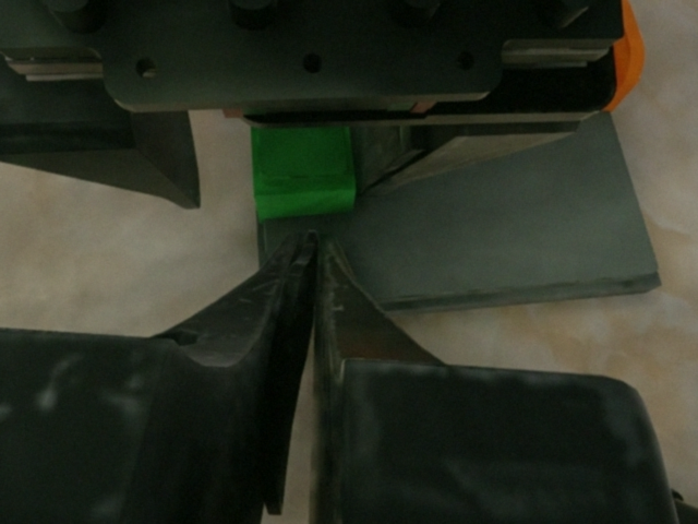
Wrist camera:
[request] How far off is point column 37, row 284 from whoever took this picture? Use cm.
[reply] Around 16.9 centimeters
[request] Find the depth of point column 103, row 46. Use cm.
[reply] Around 6.3 centimeters
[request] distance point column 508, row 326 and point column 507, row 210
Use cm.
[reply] Around 3.8 centimeters
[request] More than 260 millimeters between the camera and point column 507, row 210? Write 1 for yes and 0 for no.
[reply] 0
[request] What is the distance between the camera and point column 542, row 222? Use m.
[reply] Around 0.171 meters
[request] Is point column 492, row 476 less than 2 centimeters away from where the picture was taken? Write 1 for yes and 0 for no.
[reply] 0
